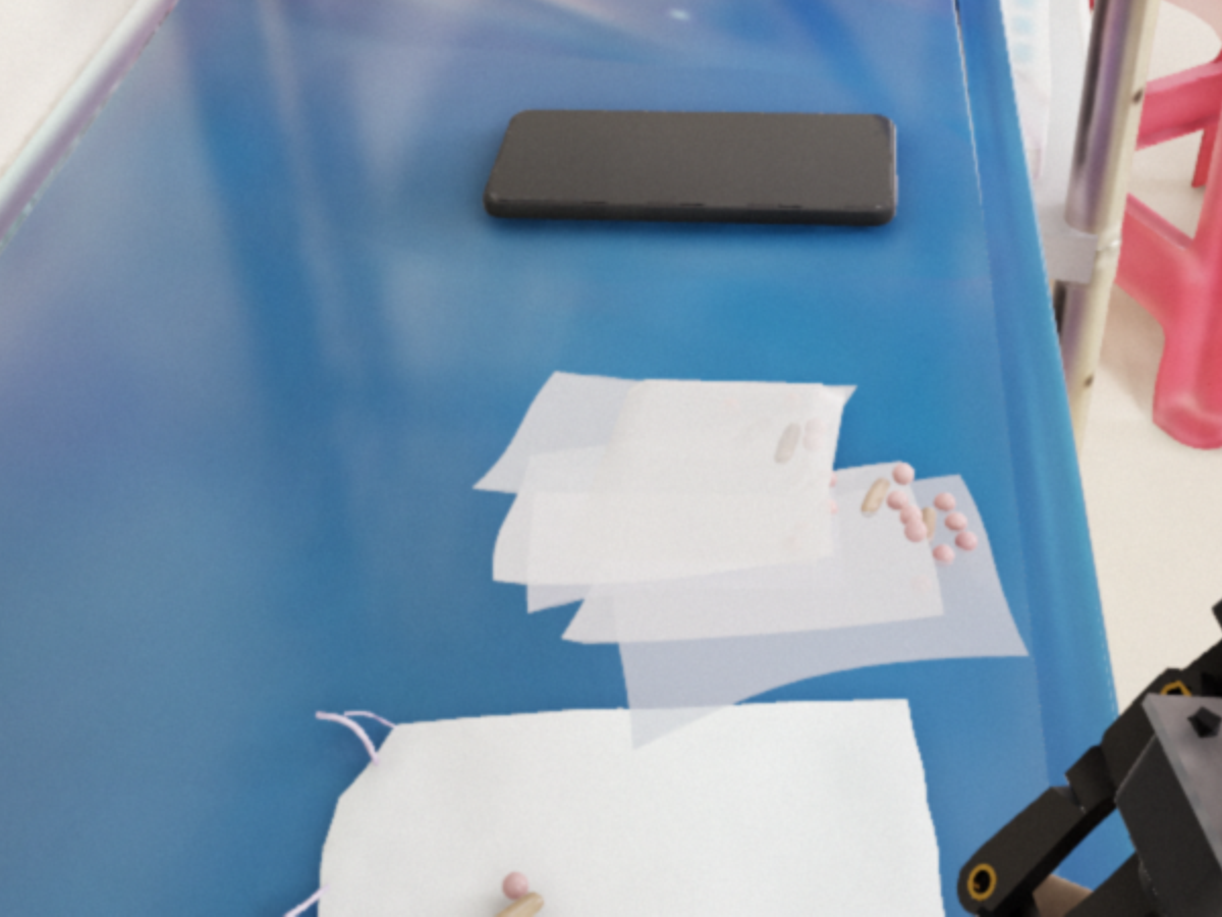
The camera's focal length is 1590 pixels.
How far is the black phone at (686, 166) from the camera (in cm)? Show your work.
Actual size ≈ 15.2 cm
Opposite edges: (495, 164), (895, 170)
Size in the image = √((895 − 495)² + (170 − 164)²) = 400 px
Depth = focal length × actual size ÷ size in the image = 1590 × 15.2 ÷ 400 = 60.4 cm
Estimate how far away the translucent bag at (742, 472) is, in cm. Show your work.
Actual size ≈ 6.6 cm
Opposite edges: (598, 468), (830, 475)
Size in the image = √((830 − 598)² + (475 − 468)²) = 232 px
Depth = focal length × actual size ÷ size in the image = 1590 × 6.6 ÷ 232 = 45.2 cm
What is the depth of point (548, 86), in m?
0.675
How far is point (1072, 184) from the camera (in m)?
0.916
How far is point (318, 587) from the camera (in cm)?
45.2
